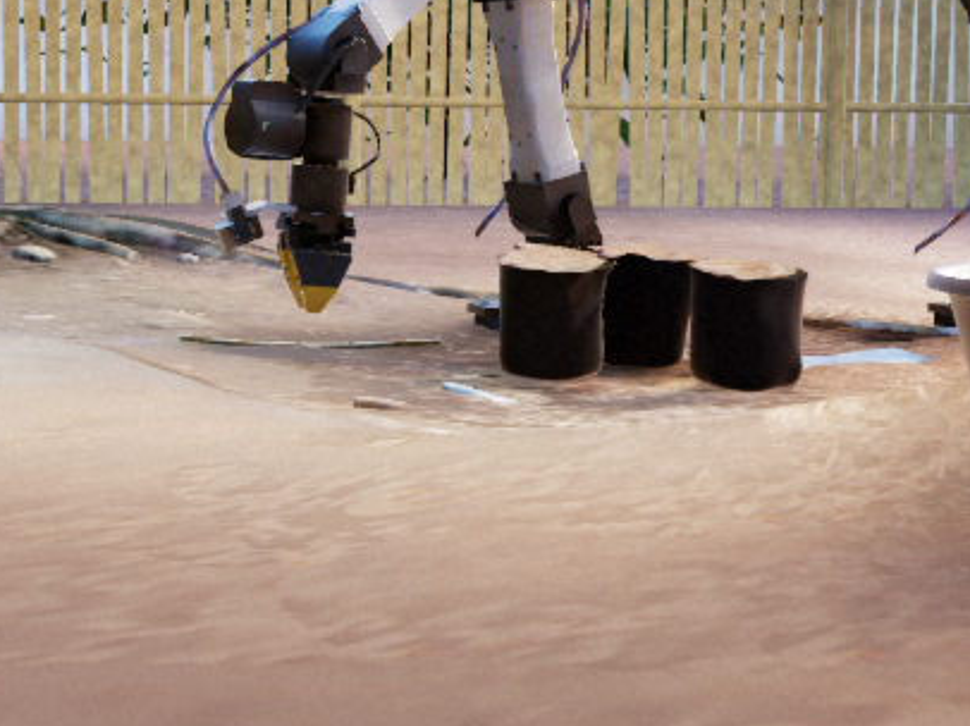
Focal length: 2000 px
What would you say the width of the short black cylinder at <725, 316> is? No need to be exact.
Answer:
0.1 metres
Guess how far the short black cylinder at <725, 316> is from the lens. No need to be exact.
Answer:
1.7 metres
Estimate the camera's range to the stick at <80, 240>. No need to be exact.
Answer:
2.4 metres
